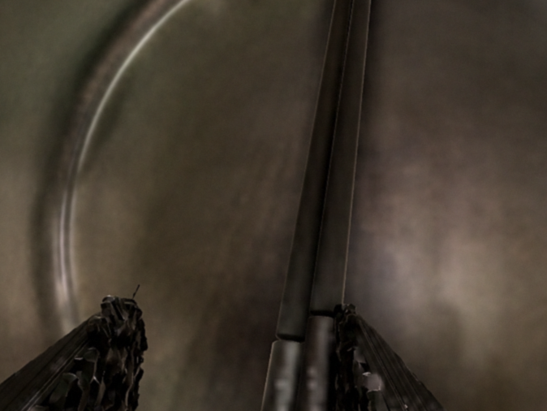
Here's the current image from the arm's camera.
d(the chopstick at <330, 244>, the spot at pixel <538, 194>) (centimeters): 6.7
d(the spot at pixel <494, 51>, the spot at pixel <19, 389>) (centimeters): 13.1
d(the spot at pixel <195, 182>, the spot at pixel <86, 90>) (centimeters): 4.2
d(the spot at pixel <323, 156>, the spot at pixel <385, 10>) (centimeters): 5.8
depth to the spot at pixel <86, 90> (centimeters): 15.9
